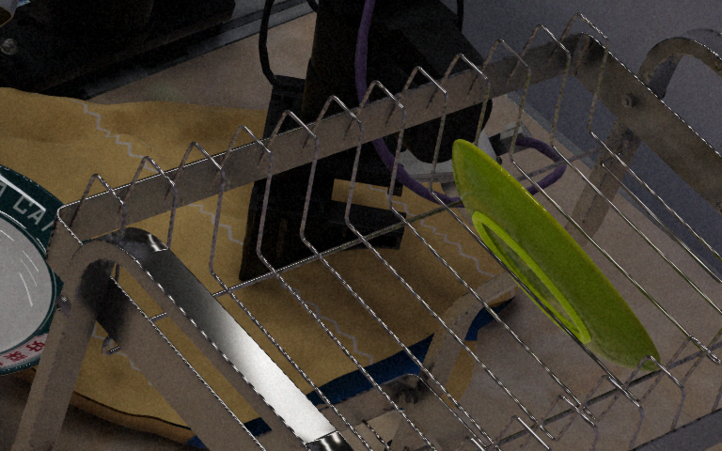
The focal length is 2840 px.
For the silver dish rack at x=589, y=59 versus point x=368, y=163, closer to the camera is the silver dish rack at x=589, y=59.
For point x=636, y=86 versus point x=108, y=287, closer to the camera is point x=108, y=287.
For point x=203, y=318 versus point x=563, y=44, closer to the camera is point x=203, y=318.
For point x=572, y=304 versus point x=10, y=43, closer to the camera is point x=572, y=304.
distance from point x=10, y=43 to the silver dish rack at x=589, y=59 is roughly 0.55 m
